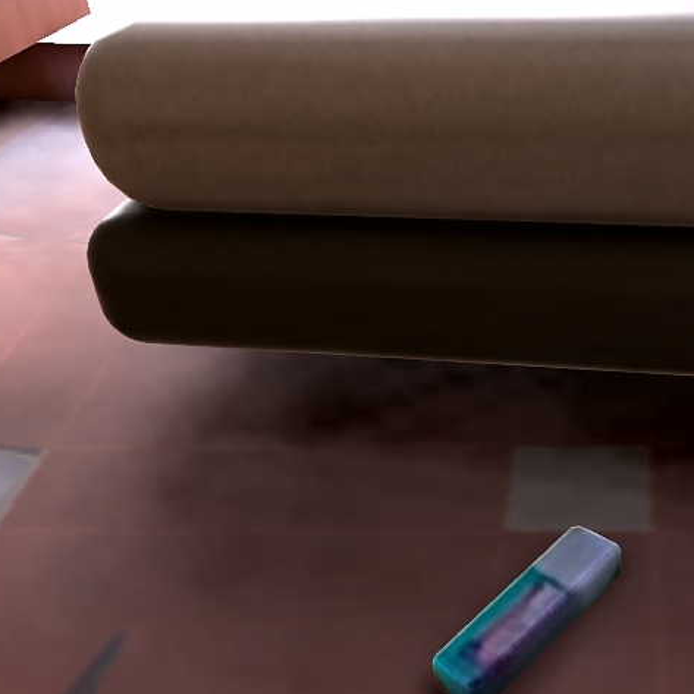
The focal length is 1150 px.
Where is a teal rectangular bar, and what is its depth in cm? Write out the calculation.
Position in the image: (501, 624)
Endpoints: (502, 591), (552, 641)
Size in the image = sqrt((552 - 502)^2 + (641 - 591)^2) = 71 px
Physical size ≈ 2.9 cm
Distance = focal length * physical size / size in the image = 1150 * 2.9 / 71 = 47.0 cm
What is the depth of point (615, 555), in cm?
48.5
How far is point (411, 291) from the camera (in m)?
0.53
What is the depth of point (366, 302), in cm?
53.6
